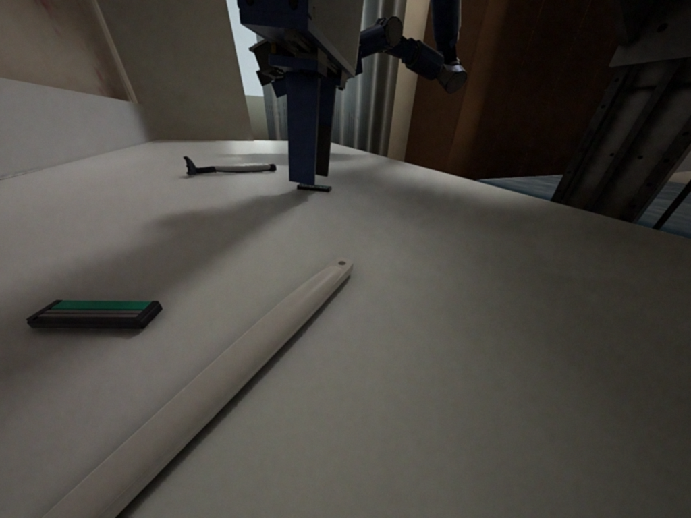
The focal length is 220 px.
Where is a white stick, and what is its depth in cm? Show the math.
Position in the image: (204, 404)
Edges: (190, 382), (217, 412)
Span in the image = sqrt((217 - 190)^2 + (412 - 382)^2) = 40 px
Physical span ≈ 1.0 cm
Distance = focal length * physical span / span in the image = 220 * 1.0 / 40 = 5.5 cm
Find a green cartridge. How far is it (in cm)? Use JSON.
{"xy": [127, 320], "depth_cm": 8.0}
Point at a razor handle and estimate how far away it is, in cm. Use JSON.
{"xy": [247, 168], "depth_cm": 31.8}
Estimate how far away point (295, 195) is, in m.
0.233
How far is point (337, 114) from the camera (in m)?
1.747
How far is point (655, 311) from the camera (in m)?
0.101
